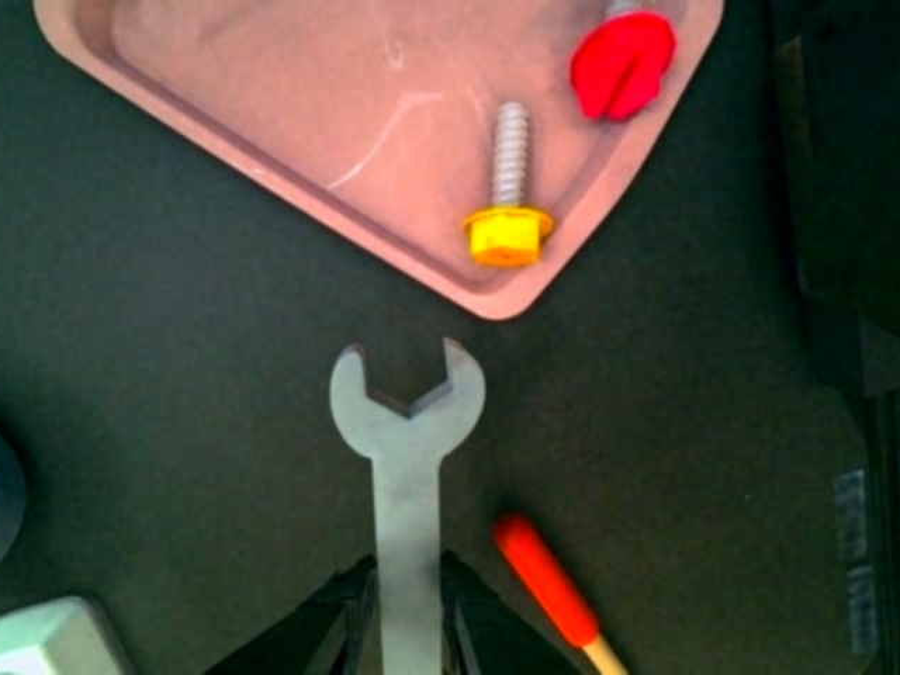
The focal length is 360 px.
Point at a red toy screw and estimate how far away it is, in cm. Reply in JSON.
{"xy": [639, 42], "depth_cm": 11.5}
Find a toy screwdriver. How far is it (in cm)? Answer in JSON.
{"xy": [551, 578], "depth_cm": 17.5}
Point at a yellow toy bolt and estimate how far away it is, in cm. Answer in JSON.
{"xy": [519, 235], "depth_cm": 12.7}
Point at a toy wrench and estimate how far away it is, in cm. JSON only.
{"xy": [402, 431], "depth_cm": 10.2}
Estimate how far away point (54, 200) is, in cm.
15.4
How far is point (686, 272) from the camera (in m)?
0.16
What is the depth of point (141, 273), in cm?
16.1
